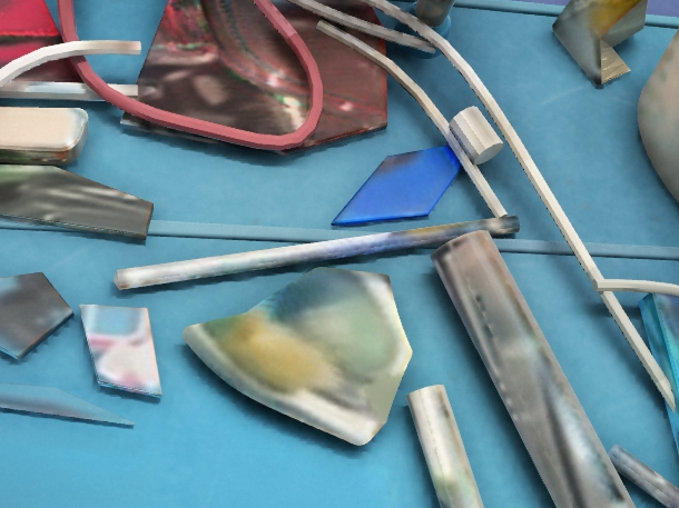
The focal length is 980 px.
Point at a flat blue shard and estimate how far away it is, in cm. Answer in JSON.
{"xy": [430, 178], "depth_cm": 29.2}
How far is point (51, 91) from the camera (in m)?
0.274
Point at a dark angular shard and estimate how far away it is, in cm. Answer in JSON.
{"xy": [89, 199], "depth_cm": 26.5}
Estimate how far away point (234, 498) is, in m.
0.246
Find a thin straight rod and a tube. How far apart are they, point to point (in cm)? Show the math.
Thin straight rod: pixel (308, 249), depth ≈ 27.1 cm
Tube: pixel (593, 482), depth ≈ 24.7 cm
Gap across the image ≈ 9.4 cm
Depth gap = 27.1 - 24.7 = 2.4 cm
Straight-line distance = √(gap across the image² + depth gap²) = √(9.4² + 2.4²) = 9.7 cm
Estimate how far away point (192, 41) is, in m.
0.291
